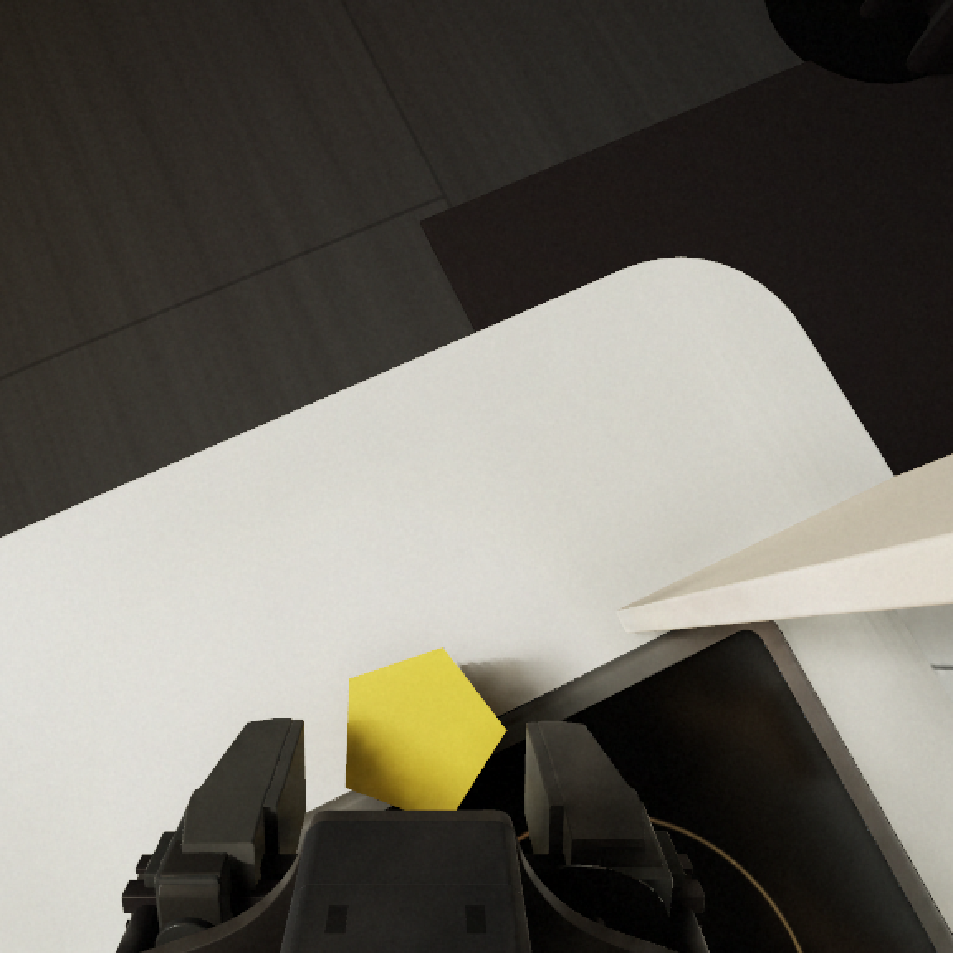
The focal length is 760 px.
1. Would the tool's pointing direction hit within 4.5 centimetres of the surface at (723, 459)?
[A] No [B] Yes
A
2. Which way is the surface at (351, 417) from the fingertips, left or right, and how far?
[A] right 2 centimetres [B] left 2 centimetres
B
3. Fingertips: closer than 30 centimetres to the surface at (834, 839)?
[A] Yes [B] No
A
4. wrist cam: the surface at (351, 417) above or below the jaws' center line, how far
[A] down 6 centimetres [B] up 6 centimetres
B
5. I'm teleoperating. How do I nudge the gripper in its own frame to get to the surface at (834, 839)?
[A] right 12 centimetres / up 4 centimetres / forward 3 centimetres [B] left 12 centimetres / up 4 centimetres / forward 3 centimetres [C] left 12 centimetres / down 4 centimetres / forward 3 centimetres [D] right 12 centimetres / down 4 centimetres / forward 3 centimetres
D
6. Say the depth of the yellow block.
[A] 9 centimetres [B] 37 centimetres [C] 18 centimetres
C
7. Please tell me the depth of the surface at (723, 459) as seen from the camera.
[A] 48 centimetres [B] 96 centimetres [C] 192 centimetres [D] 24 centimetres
D
